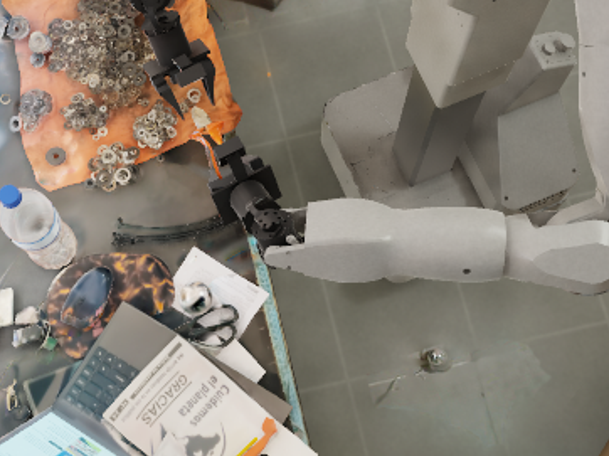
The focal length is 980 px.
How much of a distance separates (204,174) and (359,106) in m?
1.005

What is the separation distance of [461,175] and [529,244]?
122.6 centimetres

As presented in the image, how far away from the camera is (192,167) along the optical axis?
5.581 ft

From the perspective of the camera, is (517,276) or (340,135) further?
(340,135)

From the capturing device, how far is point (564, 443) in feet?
8.586

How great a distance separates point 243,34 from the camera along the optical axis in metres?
2.957

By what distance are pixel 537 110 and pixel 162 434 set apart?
1.306 metres

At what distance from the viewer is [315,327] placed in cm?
269.7

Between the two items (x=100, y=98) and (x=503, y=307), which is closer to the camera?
(x=100, y=98)

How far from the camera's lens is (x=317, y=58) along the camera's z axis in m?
2.937

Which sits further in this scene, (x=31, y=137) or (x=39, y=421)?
(x=31, y=137)

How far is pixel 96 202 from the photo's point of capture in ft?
5.511

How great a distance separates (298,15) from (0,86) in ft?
4.579

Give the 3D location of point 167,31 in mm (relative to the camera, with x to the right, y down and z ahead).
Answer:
(-210, -301, 1500)

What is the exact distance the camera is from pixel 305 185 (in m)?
2.818

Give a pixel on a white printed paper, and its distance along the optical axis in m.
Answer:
(226, 281), 1.640 m

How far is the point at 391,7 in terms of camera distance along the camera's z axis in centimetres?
298.8

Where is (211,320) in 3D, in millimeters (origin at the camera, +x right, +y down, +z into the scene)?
(-155, 153, 1620)
